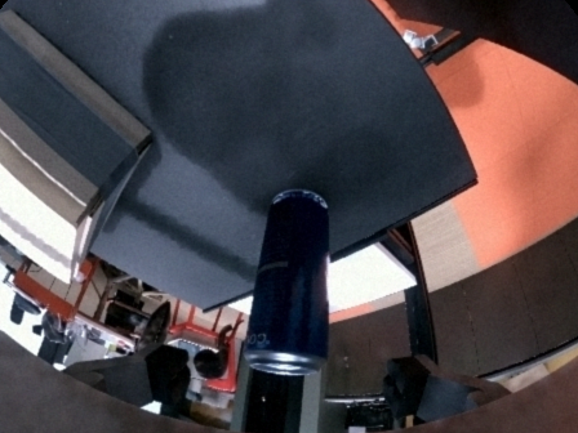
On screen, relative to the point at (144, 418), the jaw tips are higher.
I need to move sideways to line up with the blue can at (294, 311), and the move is 0.3 cm right.
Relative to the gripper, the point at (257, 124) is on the left.
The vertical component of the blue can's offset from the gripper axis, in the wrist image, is 1.0 cm up.
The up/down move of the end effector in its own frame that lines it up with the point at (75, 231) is 5.3 cm up.
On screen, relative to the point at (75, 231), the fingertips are lower.
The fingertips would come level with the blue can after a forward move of 5.2 cm.
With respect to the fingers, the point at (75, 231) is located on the left.
